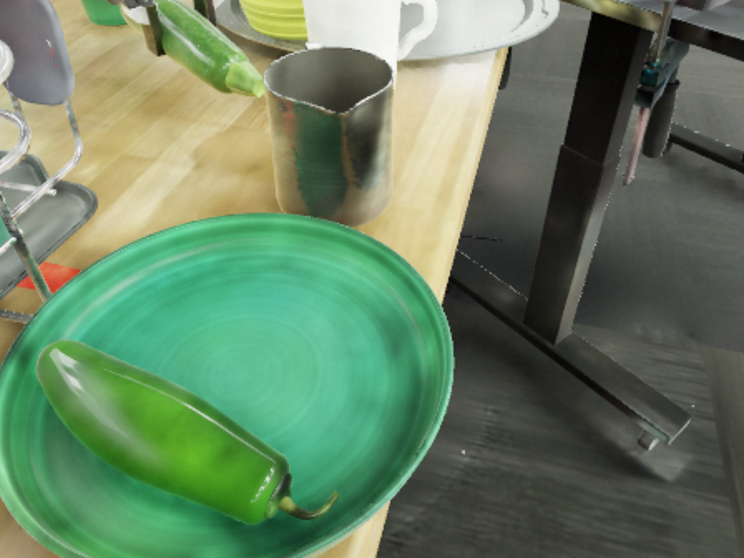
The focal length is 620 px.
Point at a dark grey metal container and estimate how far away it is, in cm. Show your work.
Location: (349, 160)
Opposite edges: (270, 134), (393, 136)
Apparent size = √((393 − 270)² + (136 − 134)²) = 123 px
Actual size ≈ 6.5 cm
Distance = focal length × actual size ÷ apparent size = 620 × 6.5 ÷ 123 = 32.8 cm
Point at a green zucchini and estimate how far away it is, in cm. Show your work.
Location: (200, 52)
Opposite edges: (184, 69), (217, 28)
Apparent size = √((217 − 184)² + (69 − 28)²) = 53 px
Actual size ≈ 3.8 cm
Distance = focal length × actual size ÷ apparent size = 620 × 3.8 ÷ 53 = 44.5 cm
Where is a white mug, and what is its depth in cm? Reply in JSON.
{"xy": [339, 5], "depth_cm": 42.1}
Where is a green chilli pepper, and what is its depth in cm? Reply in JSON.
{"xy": [210, 469], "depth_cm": 21.1}
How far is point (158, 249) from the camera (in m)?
0.320
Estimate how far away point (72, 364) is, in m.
0.238
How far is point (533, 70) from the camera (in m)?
2.288
